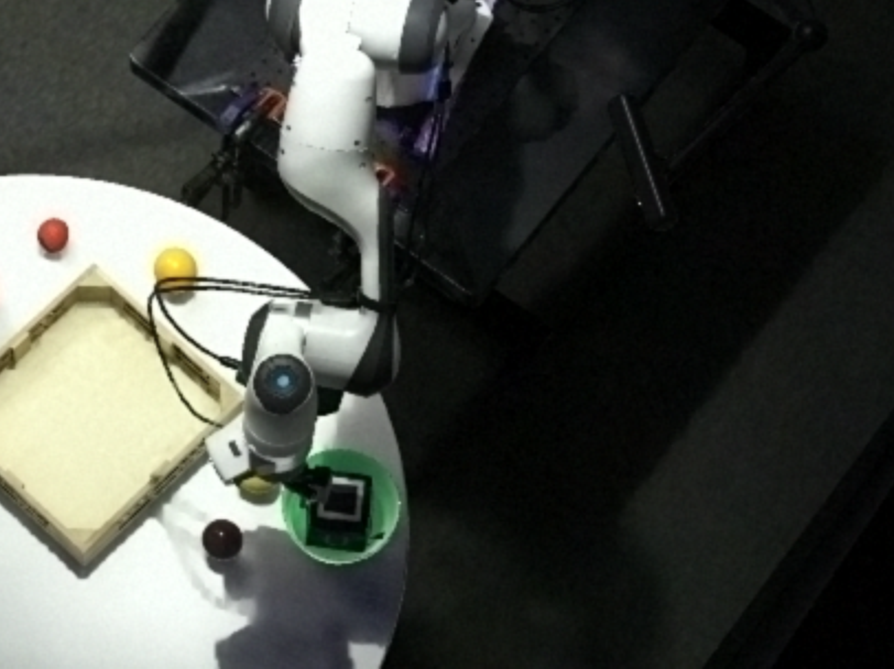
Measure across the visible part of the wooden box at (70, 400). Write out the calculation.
True size ≈ 29.0 cm
Opposite edges: (11, 338), (160, 495)
Size in pixels = √((160 - 11)² + (495 - 338)²) = 216 px
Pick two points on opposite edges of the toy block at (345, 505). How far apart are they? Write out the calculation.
True size ≈ 10.0 cm
Opposite edges: (343, 550), (348, 473)
Size in pixels = √((348 - 343)² + (550 - 473)²) = 77 px
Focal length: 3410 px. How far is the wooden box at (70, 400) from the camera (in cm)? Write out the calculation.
Distance = focal length · true size / size in pixels = 3410 · 29.0 / 216 = 457.8 cm
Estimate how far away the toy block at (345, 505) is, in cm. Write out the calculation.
Distance = focal length · true size / size in pixels = 3410 · 10.0 / 77 = 442.9 cm
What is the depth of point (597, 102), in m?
4.68
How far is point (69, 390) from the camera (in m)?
4.51
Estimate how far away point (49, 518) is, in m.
4.37
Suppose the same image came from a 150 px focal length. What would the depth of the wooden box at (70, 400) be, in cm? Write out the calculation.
Distance = focal length · true size / size in pixels = 150 · 29.0 / 216 = 20.1 cm
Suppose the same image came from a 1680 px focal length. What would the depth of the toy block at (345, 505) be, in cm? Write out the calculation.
Distance = focal length · true size / size in pixels = 1680 · 10.0 / 77 = 218.2 cm
